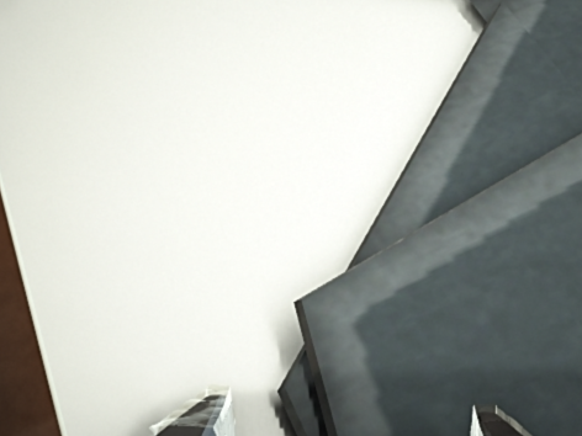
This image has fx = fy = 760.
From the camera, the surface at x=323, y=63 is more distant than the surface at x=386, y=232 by 28 mm.
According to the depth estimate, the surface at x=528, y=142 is 131 mm from the camera.
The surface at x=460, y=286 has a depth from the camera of 113 mm.
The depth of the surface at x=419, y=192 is 127 mm.
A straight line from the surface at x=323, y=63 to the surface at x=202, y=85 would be 24 mm long.
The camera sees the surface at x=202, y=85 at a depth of 152 mm.
